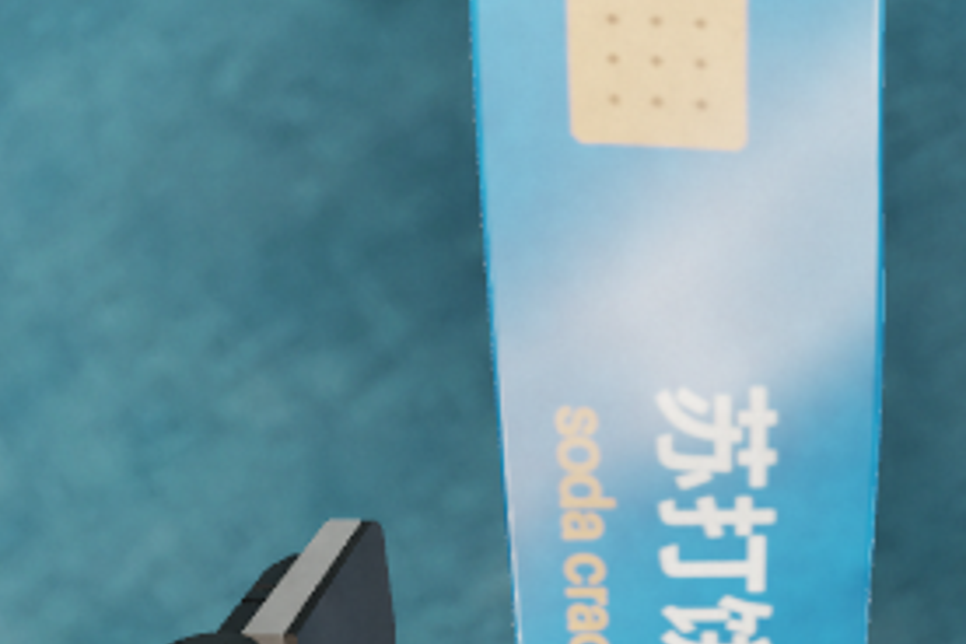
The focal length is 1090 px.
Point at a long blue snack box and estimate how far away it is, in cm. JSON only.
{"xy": [747, 337], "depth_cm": 13.4}
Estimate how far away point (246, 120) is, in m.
0.22
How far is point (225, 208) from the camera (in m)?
0.23
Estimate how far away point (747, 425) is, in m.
0.14
